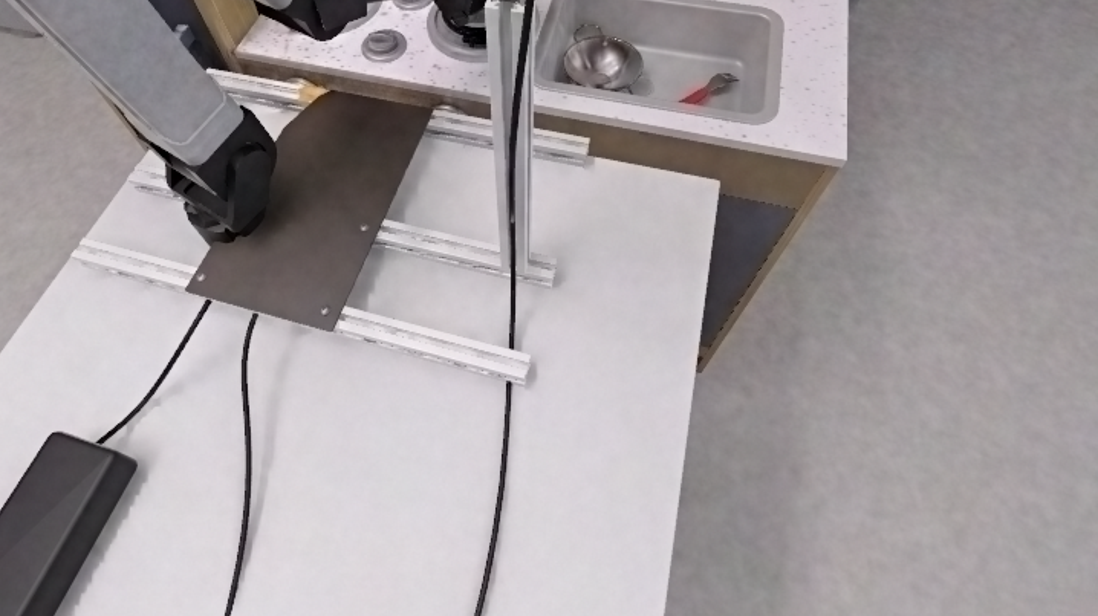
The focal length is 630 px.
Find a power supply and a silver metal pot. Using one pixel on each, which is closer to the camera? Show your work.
Power supply: at (20, 569), depth ≈ 39.6 cm
Silver metal pot: at (612, 74), depth ≈ 78.7 cm
Compare the depths: 39.6 < 78.7
Closer: power supply
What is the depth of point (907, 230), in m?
1.255
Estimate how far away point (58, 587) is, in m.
0.406
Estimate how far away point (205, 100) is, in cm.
43.7
